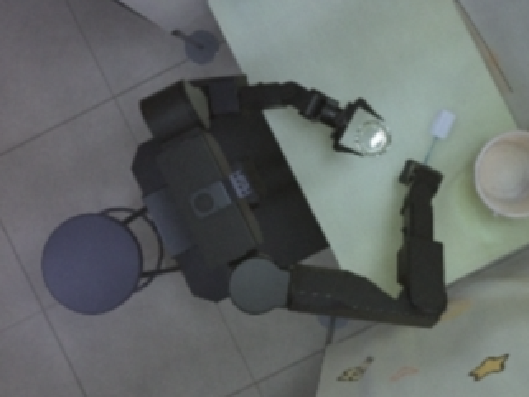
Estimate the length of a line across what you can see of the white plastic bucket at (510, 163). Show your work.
Real size ≈ 21.3 cm
Opposite edges: (517, 130), (517, 217)
Apparent size = 217 - 130 = 87 px
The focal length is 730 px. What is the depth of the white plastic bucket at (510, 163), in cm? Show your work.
Distance from the camera = focal length × real size / apparent size = 730 × 21.3 / 87 = 178.7 cm
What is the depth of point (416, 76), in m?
1.988
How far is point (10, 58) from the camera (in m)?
2.775
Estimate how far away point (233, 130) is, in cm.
250.5
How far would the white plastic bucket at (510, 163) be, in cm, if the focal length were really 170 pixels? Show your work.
Distance from the camera = focal length × real size / apparent size = 170 × 21.3 / 87 = 41.6 cm
